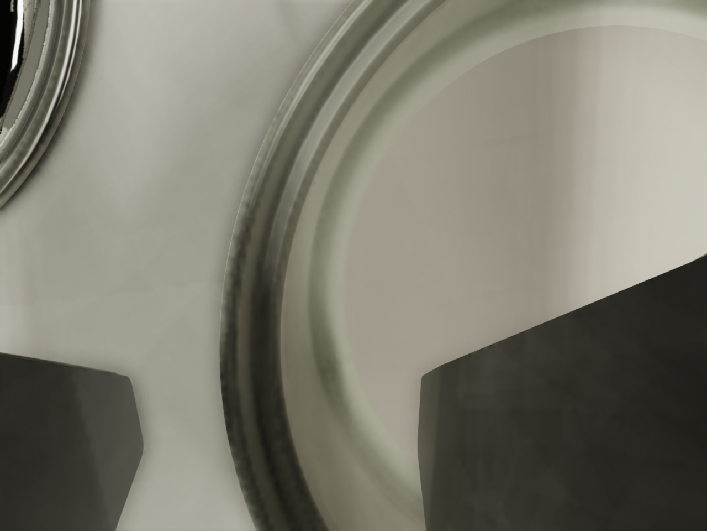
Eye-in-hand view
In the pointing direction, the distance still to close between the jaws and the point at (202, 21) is four centimetres.
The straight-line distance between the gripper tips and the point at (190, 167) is four centimetres.
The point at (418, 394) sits three centimetres from the gripper's fingertips.
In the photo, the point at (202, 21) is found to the left of the gripper.
